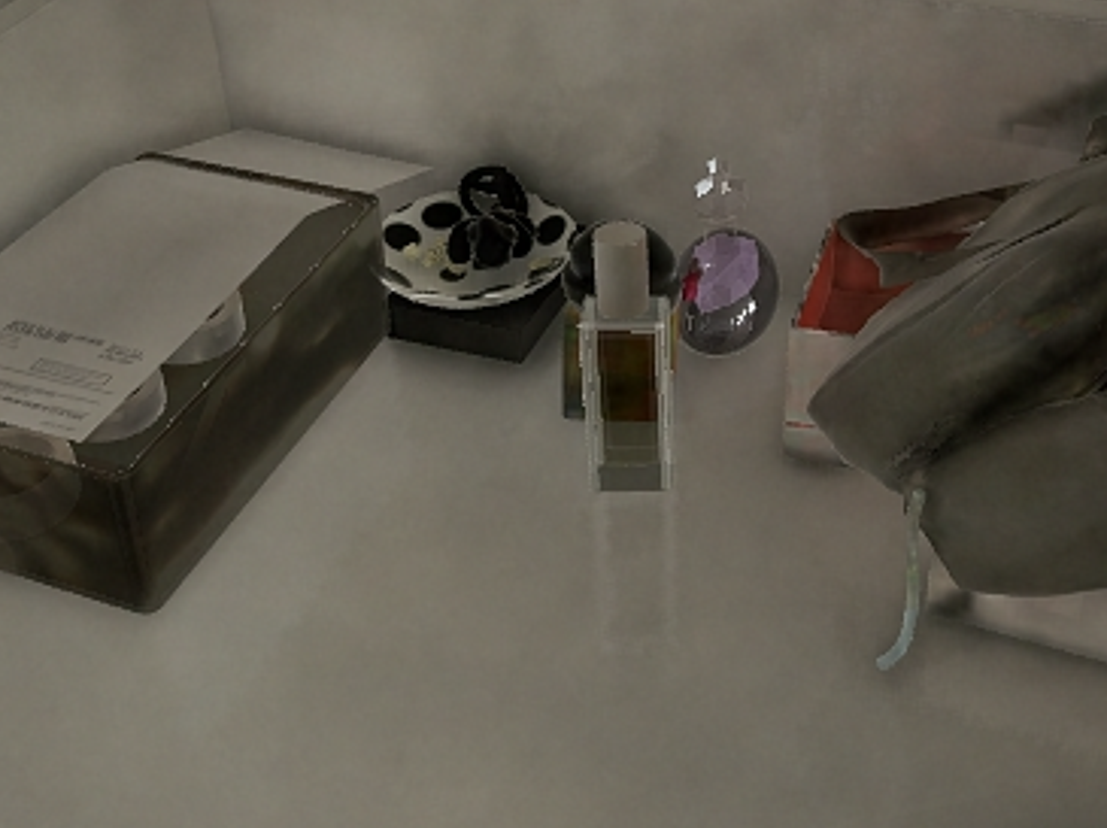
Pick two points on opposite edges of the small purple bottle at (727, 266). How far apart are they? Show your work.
Actual size ≈ 8.4 cm
Opposite edges: (727, 157), (727, 354)
Apparent size = 354 - 157 = 197 px
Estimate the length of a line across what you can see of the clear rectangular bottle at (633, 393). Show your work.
Actual size ≈ 3.5 cm
Opposite edges: (582, 396), (673, 392)
Apparent size = √((673 - 582)² + (396 - 392)²) = 91 px
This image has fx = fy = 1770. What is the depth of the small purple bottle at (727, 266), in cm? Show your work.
Distance = focal length × actual size / apparent size = 1770 × 8.4 / 197 = 75.5 cm
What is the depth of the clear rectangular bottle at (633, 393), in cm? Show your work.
Distance = focal length × actual size / apparent size = 1770 × 3.5 / 91 = 68.1 cm
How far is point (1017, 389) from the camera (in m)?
0.539
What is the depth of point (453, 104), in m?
0.830
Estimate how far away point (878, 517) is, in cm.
68.6
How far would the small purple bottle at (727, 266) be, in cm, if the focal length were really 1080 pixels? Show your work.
Distance = focal length × actual size / apparent size = 1080 × 8.4 / 197 = 46.1 cm
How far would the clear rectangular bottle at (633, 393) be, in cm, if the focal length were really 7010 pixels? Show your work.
Distance = focal length × actual size / apparent size = 7010 × 3.5 / 91 = 269.6 cm
